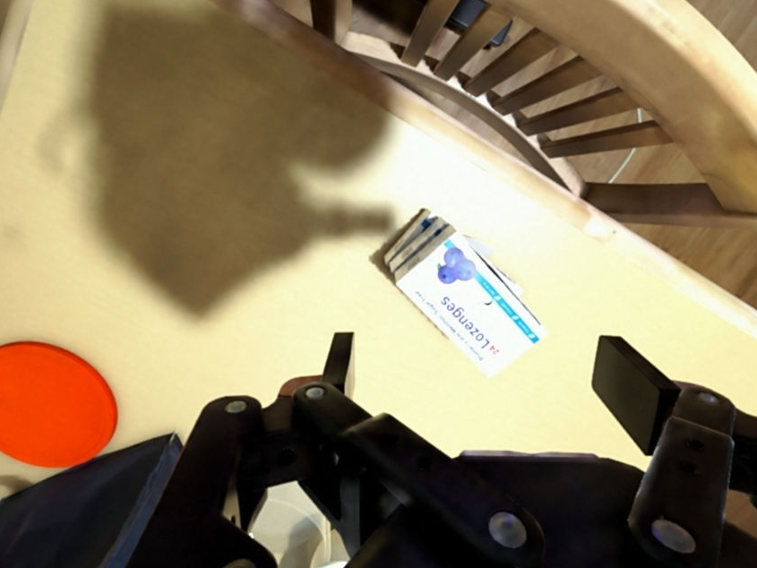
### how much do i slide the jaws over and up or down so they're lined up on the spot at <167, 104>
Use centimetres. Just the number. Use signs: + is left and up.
(22.9, 10.3)

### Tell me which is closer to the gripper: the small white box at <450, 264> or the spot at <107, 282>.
small white box at <450, 264>

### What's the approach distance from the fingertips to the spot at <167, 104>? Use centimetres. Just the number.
25.9

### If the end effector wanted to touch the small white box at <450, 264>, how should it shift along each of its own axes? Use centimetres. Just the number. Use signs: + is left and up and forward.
(-1.8, -2.2, 17.8)

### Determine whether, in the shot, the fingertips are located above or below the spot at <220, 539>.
above

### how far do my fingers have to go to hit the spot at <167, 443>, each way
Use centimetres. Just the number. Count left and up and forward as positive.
(27.3, -24.9, 24.6)

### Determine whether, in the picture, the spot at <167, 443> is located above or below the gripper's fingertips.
below

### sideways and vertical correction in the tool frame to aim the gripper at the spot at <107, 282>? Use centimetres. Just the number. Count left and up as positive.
(31.5, -6.6)

